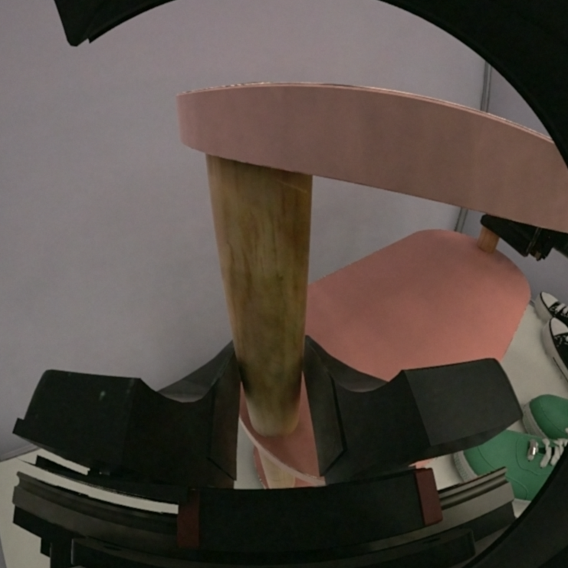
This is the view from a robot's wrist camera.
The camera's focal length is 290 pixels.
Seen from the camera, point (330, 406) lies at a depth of 86mm.
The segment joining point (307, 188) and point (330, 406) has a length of 66mm.
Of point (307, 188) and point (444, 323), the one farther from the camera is point (444, 323).
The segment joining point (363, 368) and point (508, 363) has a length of 417mm.
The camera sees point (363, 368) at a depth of 192mm.
